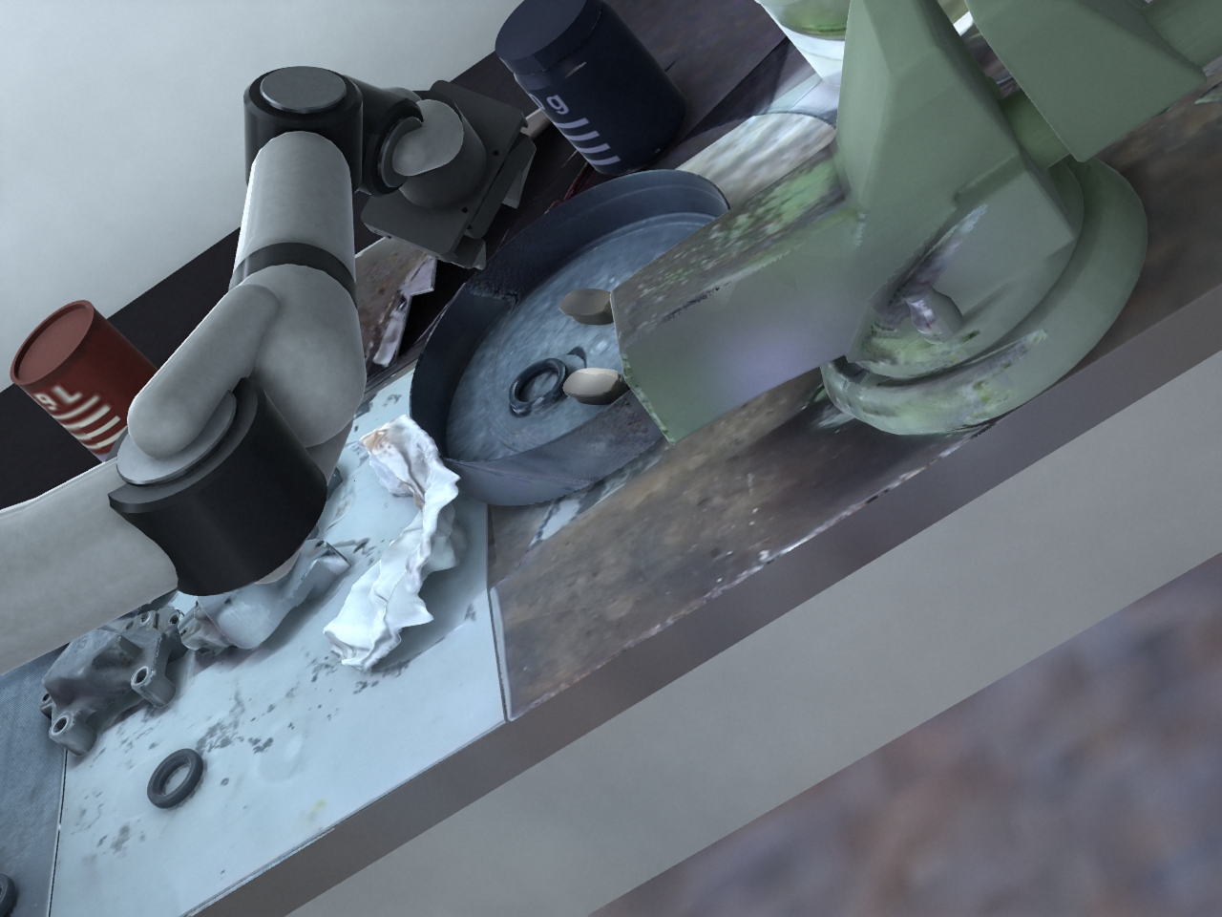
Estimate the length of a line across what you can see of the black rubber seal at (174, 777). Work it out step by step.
Physical span ≈ 4.4 cm
Edges: (153, 805), (196, 751)
Span in the image = √((196 - 153)² + (805 - 751)²) = 69 px
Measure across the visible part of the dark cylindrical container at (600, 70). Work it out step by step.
Physical span ≈ 8.6 cm
Edges: (547, 115), (638, 39)
Span in the image = √((638 - 547)² + (115 - 39)²) = 119 px
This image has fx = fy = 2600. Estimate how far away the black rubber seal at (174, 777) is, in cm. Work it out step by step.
Distance from the camera = focal length × physical span / span in the image = 2600 × 4.4 / 69 = 165.8 cm
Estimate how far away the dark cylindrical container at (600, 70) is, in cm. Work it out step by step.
Distance from the camera = focal length × physical span / span in the image = 2600 × 8.6 / 119 = 187.9 cm
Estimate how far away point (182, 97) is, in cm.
218.8
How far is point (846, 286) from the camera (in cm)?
147.5
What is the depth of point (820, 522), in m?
1.514
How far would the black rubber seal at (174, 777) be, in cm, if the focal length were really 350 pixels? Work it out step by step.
Distance from the camera = focal length × physical span / span in the image = 350 × 4.4 / 69 = 22.3 cm
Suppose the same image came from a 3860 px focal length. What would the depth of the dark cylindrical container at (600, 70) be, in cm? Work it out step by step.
Distance from the camera = focal length × physical span / span in the image = 3860 × 8.6 / 119 = 279.0 cm
